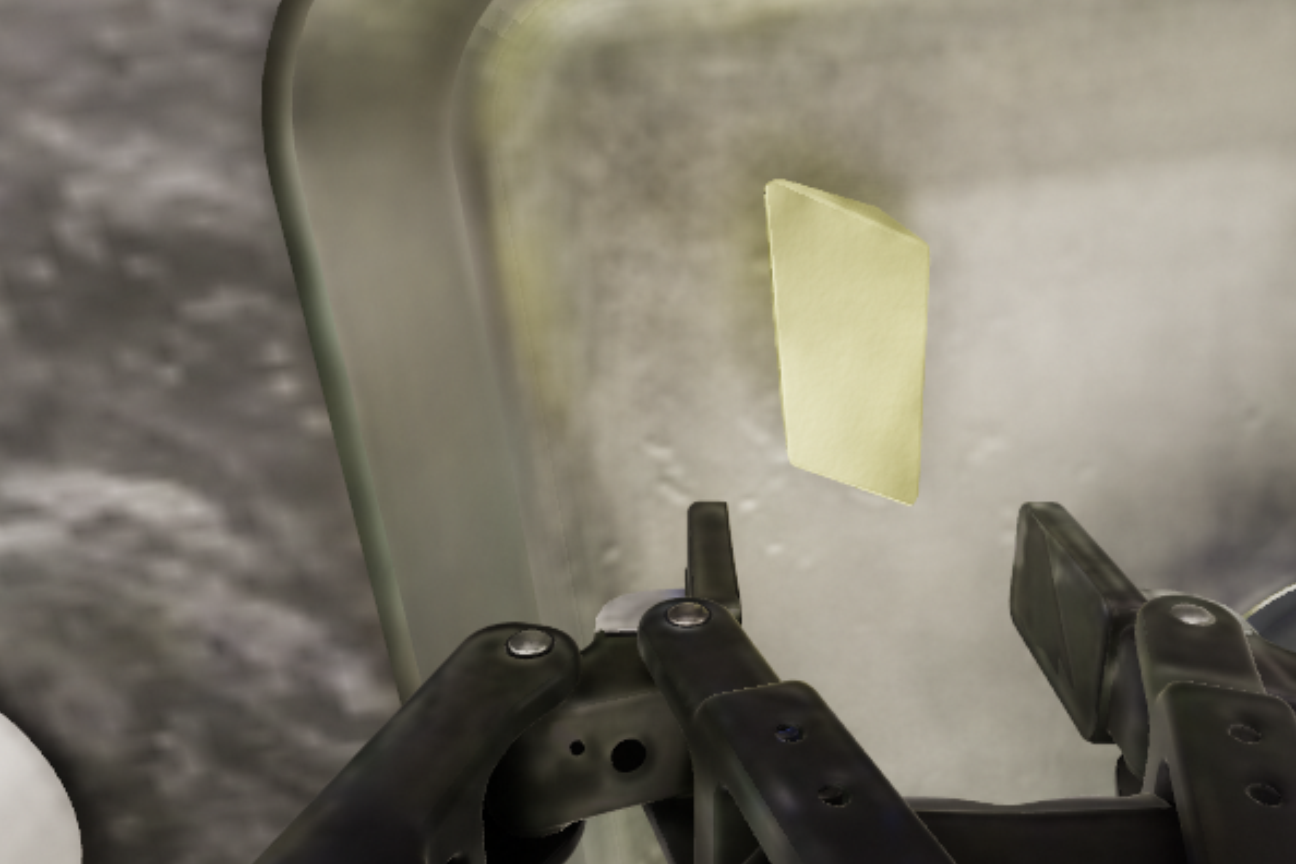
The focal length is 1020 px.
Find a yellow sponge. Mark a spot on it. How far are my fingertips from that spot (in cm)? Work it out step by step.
Where the fingertips would meet: at (869, 547), depth ~ 17.0 cm
Yellow sponge: at (856, 278), depth ~ 25.6 cm
Forward = object depth - fingertip depth = 25.6 - 17.0 = 8.6 cm
Right of the fingertips ~ 1.1 cm
Down from the fingertips ~ -5.8 cm
Straight-line distance = sqrt(forward**2 + right**2 + down**2) = sqrt(8.6**2 + 1.1**2 + (-5.8)**2) = 10.4 cm
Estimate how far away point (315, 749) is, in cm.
18.2
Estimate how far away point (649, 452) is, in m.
0.32
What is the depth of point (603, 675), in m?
0.12
